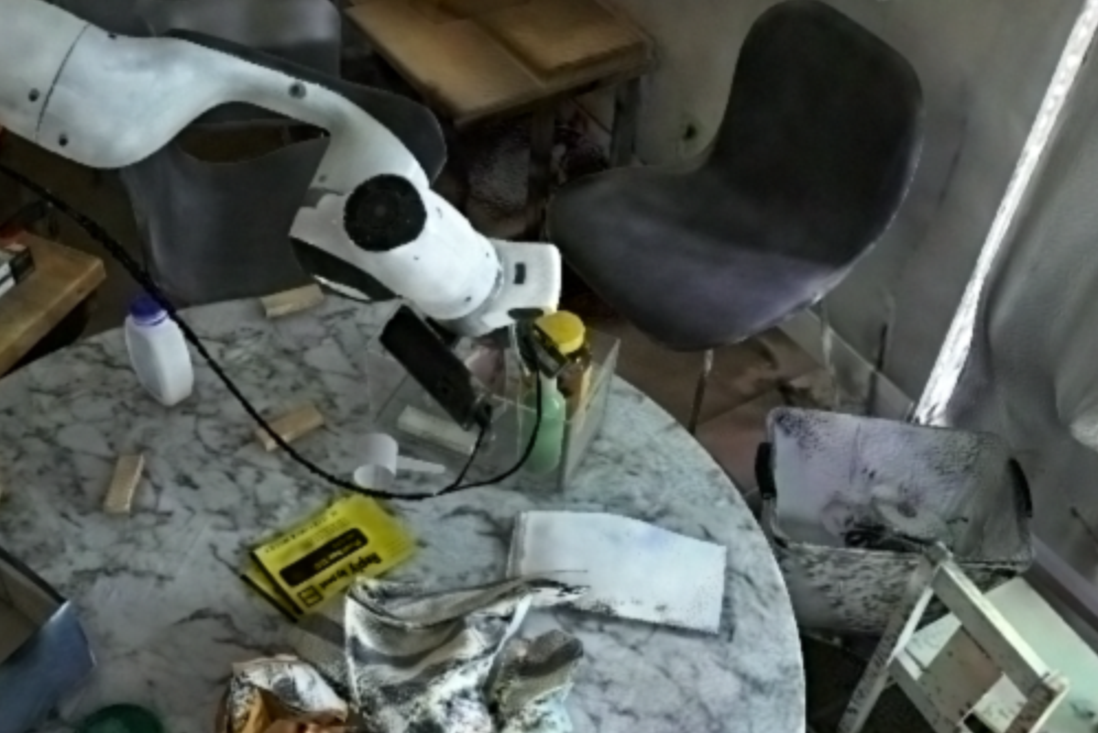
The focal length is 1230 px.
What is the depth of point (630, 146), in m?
2.828
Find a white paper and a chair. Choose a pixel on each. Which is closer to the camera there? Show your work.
White paper: pixel (667, 571), depth ≈ 133.3 cm
Chair: pixel (799, 111), depth ≈ 220.6 cm
Depths: 133.3 < 220.6
Closer: white paper
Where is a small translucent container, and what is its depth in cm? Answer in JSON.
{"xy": [377, 447], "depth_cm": 137.4}
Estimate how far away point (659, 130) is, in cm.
284.6
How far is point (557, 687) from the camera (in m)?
1.190
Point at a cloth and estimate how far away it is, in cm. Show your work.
Pixel: (397, 676)
Edge pixels: (319, 674), (574, 682)
Apparent size = √((574 − 319)² + (682 − 674)²) = 255 px
Real size ≈ 24.5 cm
Depth = focal length × real size ÷ apparent size = 1230 × 24.5 ÷ 255 = 118.2 cm
